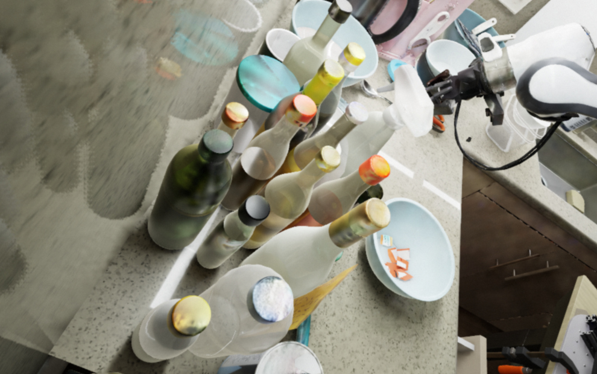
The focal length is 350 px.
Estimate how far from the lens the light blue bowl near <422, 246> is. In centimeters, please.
69 centimetres.
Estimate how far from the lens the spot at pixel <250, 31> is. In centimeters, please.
47 centimetres.
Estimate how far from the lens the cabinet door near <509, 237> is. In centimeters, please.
126 centimetres.
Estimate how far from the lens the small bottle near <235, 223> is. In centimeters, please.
39 centimetres.
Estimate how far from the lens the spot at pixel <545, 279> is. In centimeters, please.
139 centimetres.
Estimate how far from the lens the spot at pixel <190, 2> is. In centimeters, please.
18 centimetres.
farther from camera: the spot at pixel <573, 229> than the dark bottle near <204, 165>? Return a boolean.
True
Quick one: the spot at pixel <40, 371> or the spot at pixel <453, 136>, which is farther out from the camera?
The spot at pixel <453, 136>.
